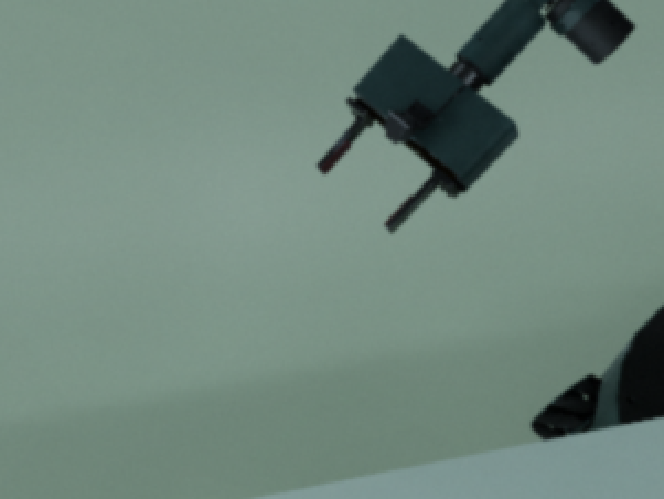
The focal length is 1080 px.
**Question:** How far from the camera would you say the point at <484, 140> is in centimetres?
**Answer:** About 104.5 centimeters

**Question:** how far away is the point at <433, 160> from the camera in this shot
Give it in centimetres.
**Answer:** About 105.7 centimeters

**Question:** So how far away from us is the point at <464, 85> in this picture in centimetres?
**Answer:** About 106.0 centimeters

